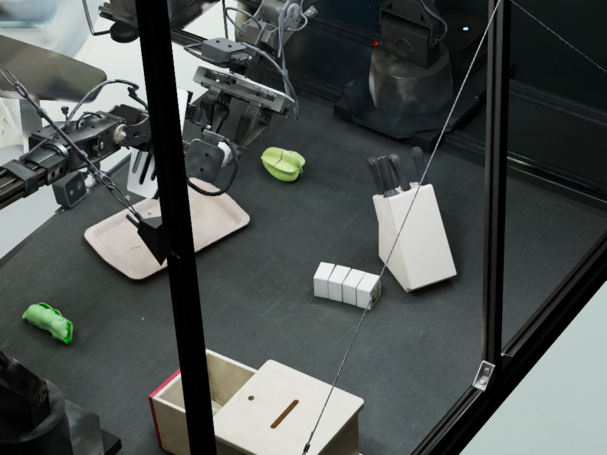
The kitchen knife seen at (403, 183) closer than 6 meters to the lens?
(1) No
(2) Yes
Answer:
(2)
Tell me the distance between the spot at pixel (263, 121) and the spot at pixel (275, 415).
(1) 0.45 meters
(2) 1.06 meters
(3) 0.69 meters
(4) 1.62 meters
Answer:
(1)
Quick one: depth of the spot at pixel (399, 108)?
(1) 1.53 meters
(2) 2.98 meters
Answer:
(2)
